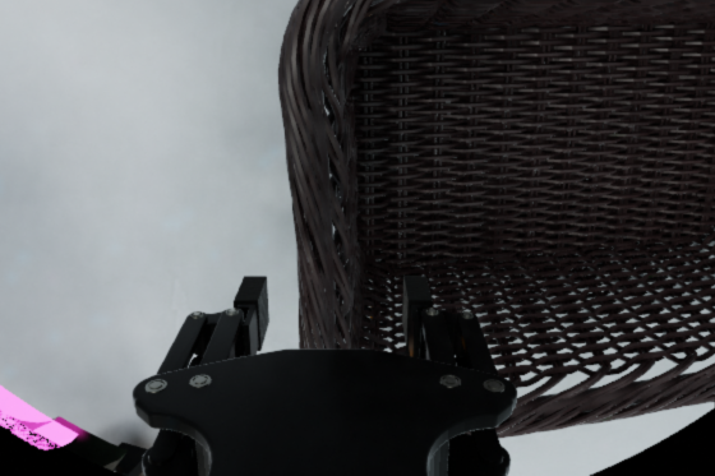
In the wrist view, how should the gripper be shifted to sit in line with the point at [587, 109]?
12.9 cm to the right, 4.8 cm up.
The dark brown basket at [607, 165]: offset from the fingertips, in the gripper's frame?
14.5 cm to the right, 1.7 cm up, 13.2 cm forward.
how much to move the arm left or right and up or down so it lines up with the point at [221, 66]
5.5 cm to the left, 7.2 cm up.
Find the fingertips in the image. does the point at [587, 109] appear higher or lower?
Higher.
